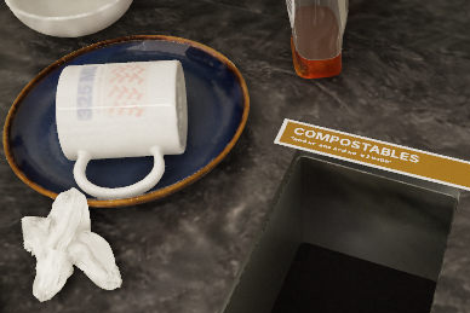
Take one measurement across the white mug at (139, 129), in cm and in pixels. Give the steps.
Actual size ≈ 11.3 cm
Opposite edges: (58, 134), (187, 127)
Size in the image = √((187 − 58)² + (134 − 127)²) = 129 px
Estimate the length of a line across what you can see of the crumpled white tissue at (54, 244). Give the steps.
Actual size ≈ 5.7 cm
Opposite edges: (28, 250), (101, 236)
Size in the image = √((101 − 28)² + (250 − 236)²) = 74 px
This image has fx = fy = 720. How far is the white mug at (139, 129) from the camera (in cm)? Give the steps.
Distance = focal length × actual size ÷ size in the image = 720 × 11.3 ÷ 129 = 63.1 cm
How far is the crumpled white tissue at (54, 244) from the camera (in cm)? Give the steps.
Distance = focal length × actual size ÷ size in the image = 720 × 5.7 ÷ 74 = 55.5 cm
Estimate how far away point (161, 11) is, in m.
0.801
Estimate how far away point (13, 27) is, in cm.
77.8
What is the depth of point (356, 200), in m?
0.679
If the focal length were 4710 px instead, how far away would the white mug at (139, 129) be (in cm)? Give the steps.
Distance = focal length × actual size ÷ size in the image = 4710 × 11.3 ÷ 129 = 412.6 cm
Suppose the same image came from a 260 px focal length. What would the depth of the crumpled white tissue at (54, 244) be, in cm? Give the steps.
Distance = focal length × actual size ÷ size in the image = 260 × 5.7 ÷ 74 = 20.0 cm
